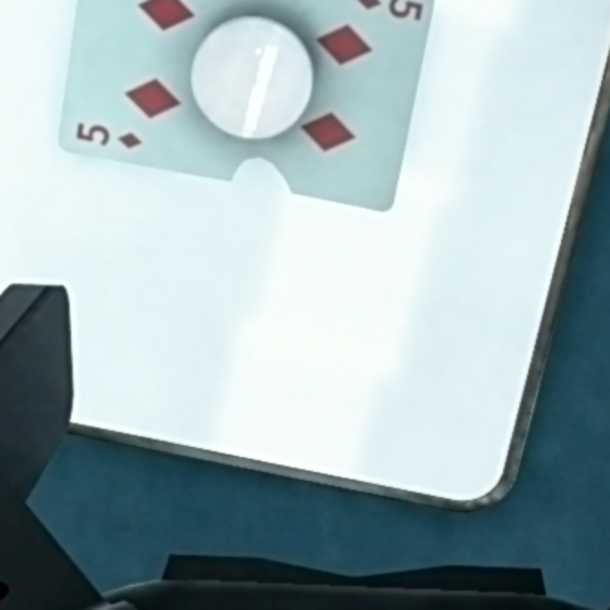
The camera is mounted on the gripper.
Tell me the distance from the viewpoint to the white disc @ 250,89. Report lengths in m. 0.249
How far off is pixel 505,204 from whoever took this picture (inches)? 10.4
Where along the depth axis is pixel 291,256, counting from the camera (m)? 0.274
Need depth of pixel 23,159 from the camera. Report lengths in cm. 27.3
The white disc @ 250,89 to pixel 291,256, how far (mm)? 47
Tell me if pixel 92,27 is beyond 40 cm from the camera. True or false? False
